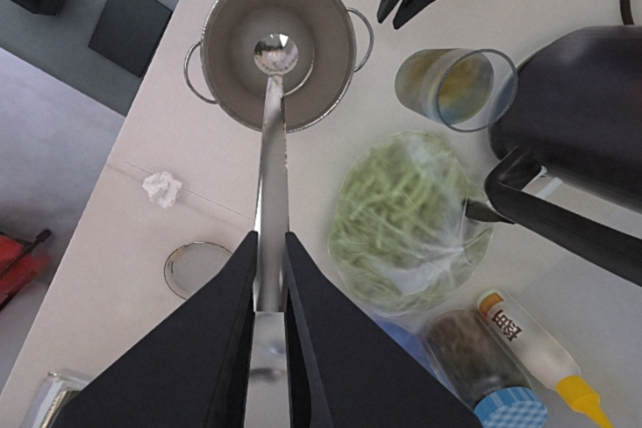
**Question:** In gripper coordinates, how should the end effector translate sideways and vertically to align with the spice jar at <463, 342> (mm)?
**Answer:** 254 millimetres to the right, 328 millimetres down.

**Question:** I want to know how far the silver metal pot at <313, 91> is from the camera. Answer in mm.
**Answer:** 311 millimetres.

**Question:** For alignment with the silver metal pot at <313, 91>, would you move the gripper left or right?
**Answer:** Right.

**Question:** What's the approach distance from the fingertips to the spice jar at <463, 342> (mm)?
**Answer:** 168 millimetres.

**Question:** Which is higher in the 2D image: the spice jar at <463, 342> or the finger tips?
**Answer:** The finger tips.

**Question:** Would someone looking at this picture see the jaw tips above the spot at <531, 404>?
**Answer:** Yes.

